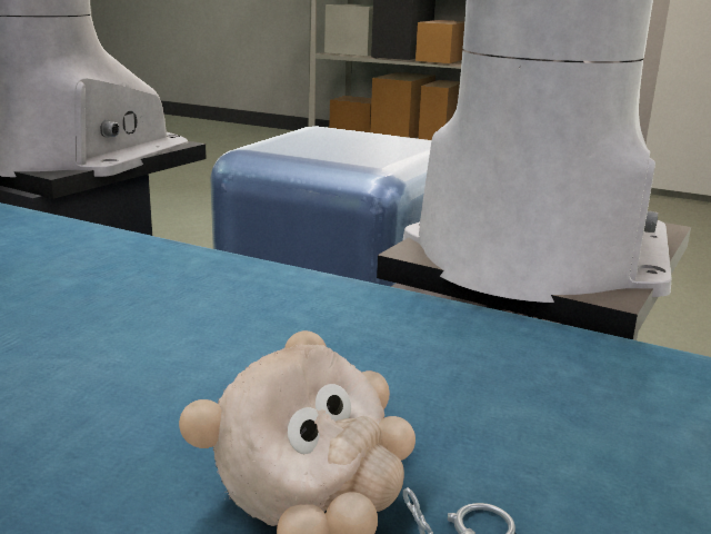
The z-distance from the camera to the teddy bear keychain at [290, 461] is 259 mm.
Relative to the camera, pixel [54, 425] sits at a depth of 335 mm.
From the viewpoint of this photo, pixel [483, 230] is 466 mm away.
